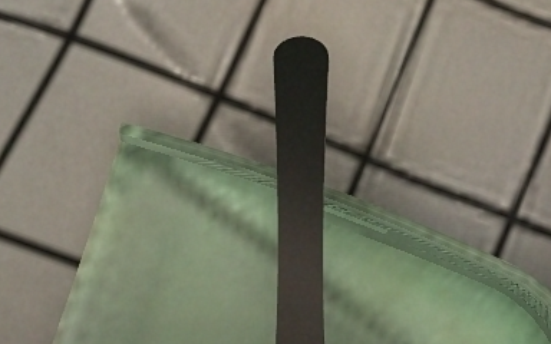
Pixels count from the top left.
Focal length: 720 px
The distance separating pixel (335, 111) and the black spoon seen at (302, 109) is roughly 4.9 centimeters.
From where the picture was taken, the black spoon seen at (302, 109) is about 12.6 centimeters away.
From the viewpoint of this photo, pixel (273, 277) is 16.8 centimeters away.
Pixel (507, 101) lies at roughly 17.2 centimeters from the camera.
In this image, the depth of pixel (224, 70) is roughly 17.8 centimeters.
